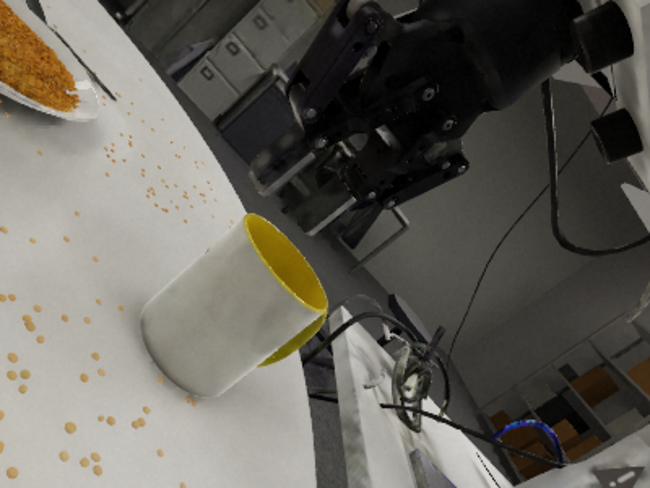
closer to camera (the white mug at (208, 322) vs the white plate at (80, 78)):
The white mug.
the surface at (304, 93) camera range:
240mm.
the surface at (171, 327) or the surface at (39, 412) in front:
The surface at (39, 412).
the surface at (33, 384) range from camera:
225mm.
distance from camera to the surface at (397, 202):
313mm.
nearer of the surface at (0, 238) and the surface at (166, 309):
The surface at (0, 238).
